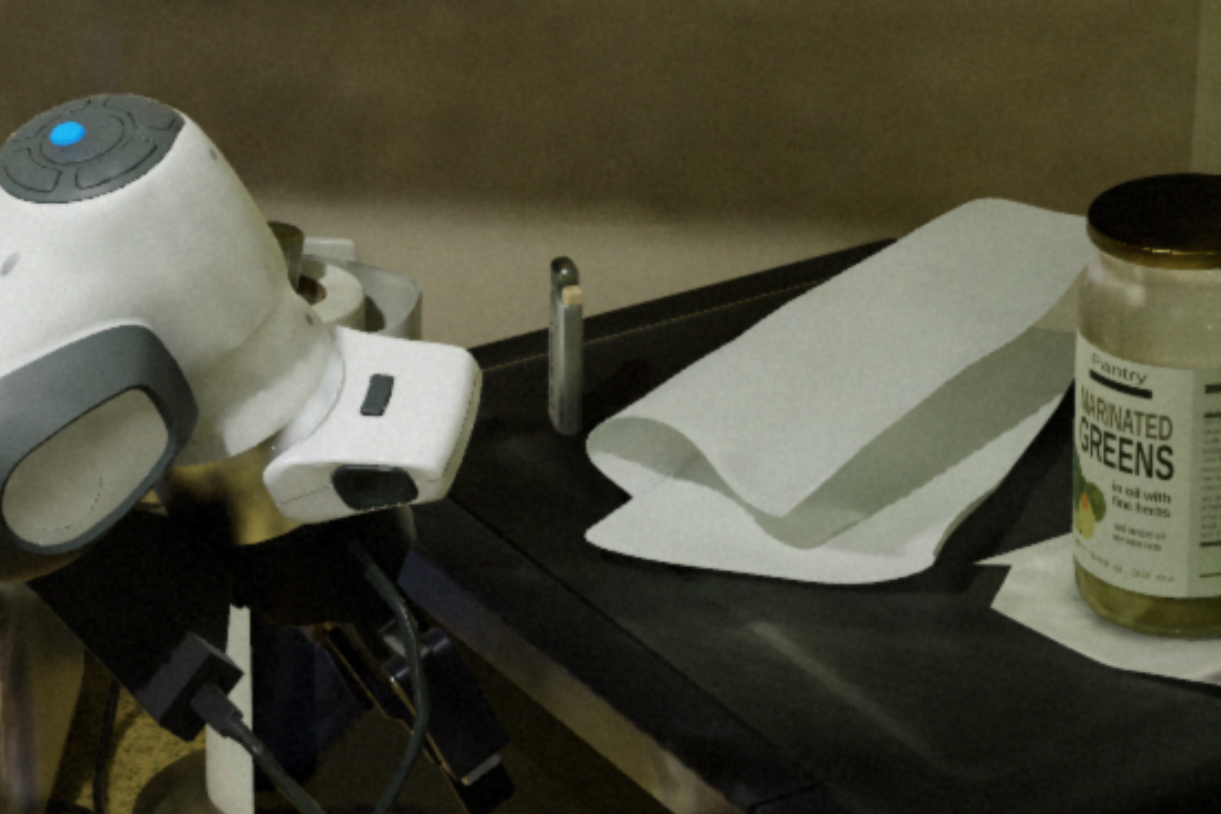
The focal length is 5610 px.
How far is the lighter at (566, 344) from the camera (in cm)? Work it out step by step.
Actual span ≈ 8.5 cm
Opposite edges: (566, 256), (566, 435)
Span in pixels = 435 - 256 = 179 px
Depth = focal length * actual span / span in pixels = 5610 * 8.5 / 179 = 266.4 cm
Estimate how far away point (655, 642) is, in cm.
240.8
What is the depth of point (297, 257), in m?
2.69
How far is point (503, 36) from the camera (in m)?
2.81
